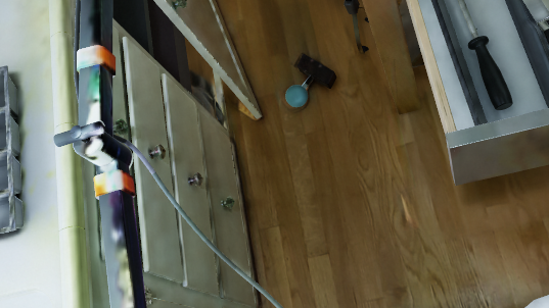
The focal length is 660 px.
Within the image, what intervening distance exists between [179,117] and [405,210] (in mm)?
617

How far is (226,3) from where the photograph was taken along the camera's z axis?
1.998m

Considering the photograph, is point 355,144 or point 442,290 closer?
point 442,290

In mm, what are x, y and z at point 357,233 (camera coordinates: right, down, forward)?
(207, 198, 1674)

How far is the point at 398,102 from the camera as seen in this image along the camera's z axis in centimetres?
165.7

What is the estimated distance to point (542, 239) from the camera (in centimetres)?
155.1

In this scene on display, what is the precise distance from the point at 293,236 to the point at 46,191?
89.4cm

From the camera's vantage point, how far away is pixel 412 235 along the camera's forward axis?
1.635 m

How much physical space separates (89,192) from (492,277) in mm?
989

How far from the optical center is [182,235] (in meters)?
1.286

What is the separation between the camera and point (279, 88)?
1859mm

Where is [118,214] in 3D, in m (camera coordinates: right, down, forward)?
(-0.118, 0.046, 0.496)

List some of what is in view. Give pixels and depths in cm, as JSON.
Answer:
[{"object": "black handled sharpening rod", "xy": [498, 99], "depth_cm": 92.7}]

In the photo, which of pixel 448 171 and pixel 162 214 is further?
pixel 448 171

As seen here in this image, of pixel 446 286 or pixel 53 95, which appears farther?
pixel 446 286

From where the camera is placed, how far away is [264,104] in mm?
1857

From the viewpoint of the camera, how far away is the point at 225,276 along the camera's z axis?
1474 mm

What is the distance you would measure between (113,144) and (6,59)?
0.602 meters
